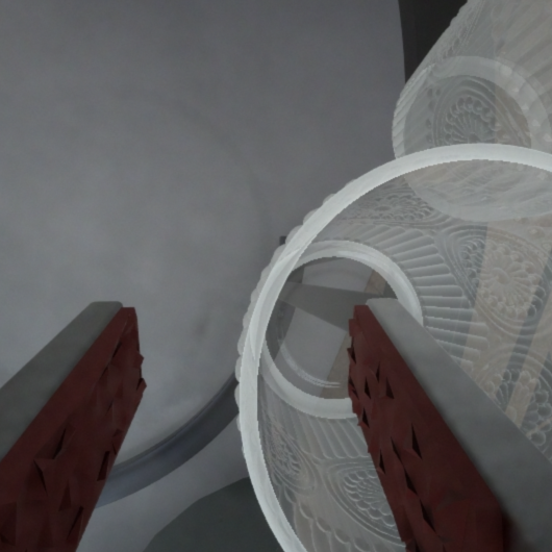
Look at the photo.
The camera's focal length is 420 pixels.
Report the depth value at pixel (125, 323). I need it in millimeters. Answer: 62
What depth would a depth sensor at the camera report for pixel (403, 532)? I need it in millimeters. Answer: 46
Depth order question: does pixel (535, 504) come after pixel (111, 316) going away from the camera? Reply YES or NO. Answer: NO
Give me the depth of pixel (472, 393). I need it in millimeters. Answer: 45
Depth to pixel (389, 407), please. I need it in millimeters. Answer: 52
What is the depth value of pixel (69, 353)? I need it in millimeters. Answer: 51
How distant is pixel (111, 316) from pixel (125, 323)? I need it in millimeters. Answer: 3
